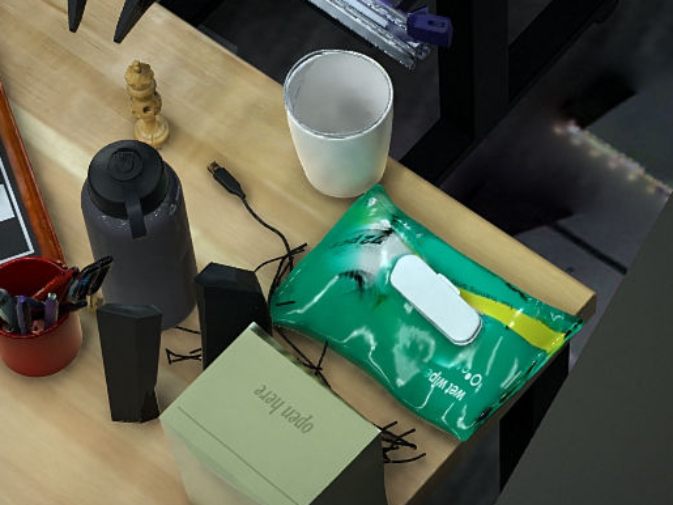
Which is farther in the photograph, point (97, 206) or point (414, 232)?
point (414, 232)

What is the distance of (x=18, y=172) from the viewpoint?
2525 mm

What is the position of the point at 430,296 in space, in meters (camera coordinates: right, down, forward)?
(0.085, 0.039, 2.404)

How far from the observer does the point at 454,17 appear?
11.228 feet

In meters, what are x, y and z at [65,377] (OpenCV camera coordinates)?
(-0.246, 0.113, 2.428)

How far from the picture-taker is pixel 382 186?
8.175ft

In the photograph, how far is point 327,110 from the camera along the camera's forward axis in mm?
2518

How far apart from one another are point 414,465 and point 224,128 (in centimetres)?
40.7

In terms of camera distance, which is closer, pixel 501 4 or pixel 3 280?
pixel 3 280

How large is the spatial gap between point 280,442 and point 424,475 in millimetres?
200

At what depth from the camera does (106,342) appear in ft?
7.537

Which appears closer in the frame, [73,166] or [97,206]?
[97,206]

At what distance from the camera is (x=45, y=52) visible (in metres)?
2.624

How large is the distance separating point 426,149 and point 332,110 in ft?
3.631

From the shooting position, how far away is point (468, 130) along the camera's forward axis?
361.5cm

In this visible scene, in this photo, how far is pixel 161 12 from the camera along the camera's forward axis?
2643 mm

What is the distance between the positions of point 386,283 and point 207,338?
187 mm
